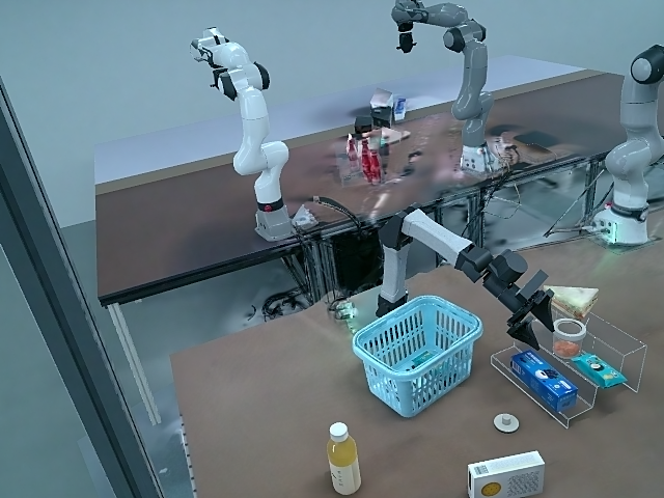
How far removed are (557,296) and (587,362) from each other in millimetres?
213

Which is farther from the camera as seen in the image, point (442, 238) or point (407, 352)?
point (407, 352)

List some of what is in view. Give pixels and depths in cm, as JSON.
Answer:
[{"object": "sandwich wedge", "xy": [581, 301], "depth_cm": 149.9}, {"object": "white narrow box", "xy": [513, 471], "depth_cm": 118.5}, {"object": "yellow juice bottle", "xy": [348, 450], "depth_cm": 122.8}, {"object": "blue box", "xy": [558, 400], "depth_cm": 136.6}, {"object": "light blue plastic basket", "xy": [404, 386], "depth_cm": 140.3}, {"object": "clear jar", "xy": [566, 329], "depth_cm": 149.1}]

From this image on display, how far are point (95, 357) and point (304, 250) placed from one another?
1.993 m

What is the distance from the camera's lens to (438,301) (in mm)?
1614

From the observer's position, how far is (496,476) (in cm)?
118.6

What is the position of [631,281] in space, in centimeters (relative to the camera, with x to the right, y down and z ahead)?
(100.8, 11.0, 188.1)

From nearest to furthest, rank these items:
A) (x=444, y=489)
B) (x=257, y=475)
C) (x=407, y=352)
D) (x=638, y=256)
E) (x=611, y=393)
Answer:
1. (x=444, y=489)
2. (x=257, y=475)
3. (x=611, y=393)
4. (x=407, y=352)
5. (x=638, y=256)

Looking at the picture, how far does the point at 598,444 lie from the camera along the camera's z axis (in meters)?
1.326

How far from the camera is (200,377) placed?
1.721m

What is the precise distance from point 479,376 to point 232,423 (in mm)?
701

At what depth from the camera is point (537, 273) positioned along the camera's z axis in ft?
4.286

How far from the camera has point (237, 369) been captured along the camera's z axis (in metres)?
1.730

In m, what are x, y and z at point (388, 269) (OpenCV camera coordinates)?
(0.165, 0.059, 1.632)

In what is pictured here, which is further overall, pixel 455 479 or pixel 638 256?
pixel 638 256

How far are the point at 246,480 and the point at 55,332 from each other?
3.475 feet

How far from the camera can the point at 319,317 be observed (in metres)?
1.919

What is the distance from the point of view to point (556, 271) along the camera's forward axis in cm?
199.1
